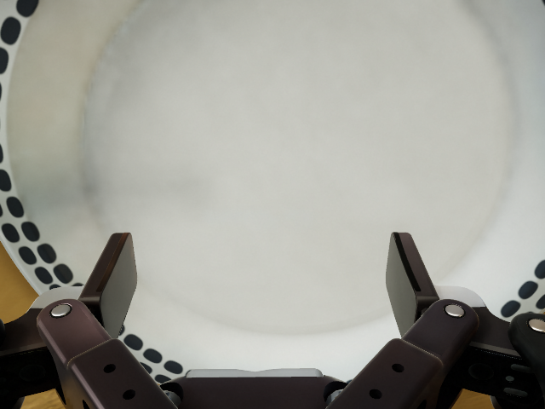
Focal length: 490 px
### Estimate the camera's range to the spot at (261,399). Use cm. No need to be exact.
10 centimetres.

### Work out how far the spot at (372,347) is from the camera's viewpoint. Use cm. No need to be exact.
25 centimetres.

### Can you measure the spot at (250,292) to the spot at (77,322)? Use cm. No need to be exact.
13 centimetres.

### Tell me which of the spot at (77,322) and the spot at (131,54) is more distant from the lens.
The spot at (131,54).

